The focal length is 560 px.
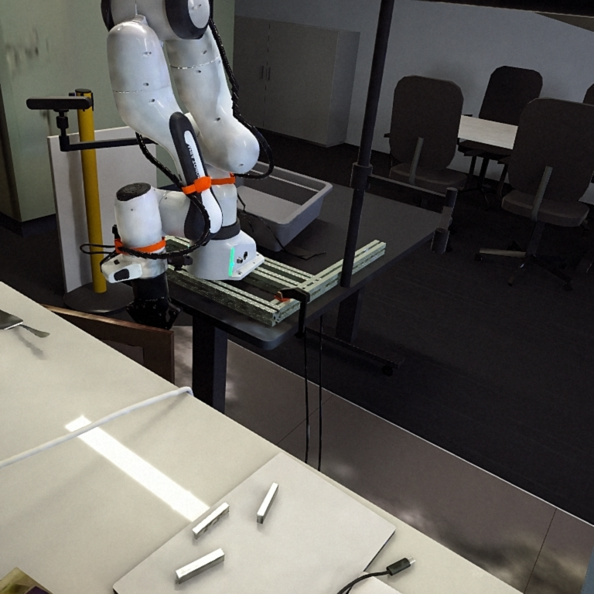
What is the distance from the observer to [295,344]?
8.766 ft

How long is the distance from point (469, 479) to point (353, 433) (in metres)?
0.45

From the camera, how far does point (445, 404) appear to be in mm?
2374

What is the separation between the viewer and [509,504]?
191.3cm

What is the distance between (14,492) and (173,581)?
0.846ft

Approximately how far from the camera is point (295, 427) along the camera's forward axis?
7.071 feet

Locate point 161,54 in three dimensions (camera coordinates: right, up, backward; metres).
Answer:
(-0.251, 0.448, -1.026)

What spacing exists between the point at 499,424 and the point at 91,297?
78.46 inches

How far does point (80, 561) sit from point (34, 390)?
346 millimetres

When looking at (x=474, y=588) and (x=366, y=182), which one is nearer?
(x=474, y=588)

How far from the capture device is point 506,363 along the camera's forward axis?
2697 millimetres

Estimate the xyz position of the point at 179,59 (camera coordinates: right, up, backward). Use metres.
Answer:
(-0.242, 0.491, -1.145)

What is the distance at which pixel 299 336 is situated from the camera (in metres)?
2.70

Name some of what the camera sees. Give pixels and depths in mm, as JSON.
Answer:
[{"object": "metal bar", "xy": [265, 509], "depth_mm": 713}, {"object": "white power cord", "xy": [63, 438], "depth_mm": 718}, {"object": "steel cake server", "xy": [13, 321], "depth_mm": 1074}]

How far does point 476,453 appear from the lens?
2123mm

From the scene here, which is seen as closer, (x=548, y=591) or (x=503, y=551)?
(x=548, y=591)

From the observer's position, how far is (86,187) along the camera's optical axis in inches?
100.56

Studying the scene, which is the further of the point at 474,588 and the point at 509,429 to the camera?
the point at 509,429
